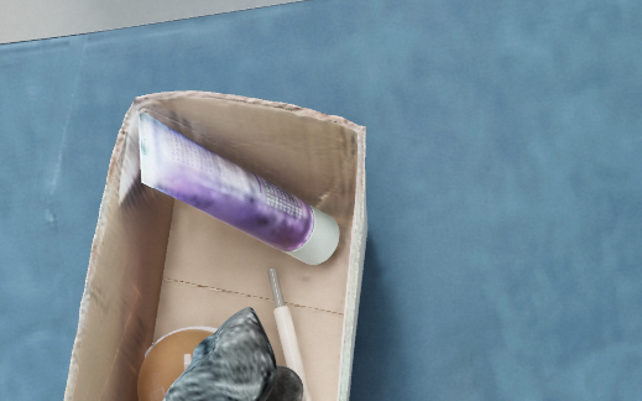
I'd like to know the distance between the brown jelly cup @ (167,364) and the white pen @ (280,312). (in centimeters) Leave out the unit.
9.5
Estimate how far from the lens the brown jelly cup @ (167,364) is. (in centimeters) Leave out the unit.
86.6
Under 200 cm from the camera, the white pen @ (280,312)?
Yes
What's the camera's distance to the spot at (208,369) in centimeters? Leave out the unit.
85.1
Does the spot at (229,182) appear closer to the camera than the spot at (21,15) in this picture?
Yes
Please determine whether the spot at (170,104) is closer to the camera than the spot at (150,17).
Yes
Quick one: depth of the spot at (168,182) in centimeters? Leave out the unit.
83.5
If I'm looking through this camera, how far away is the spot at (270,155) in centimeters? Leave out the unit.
87.8
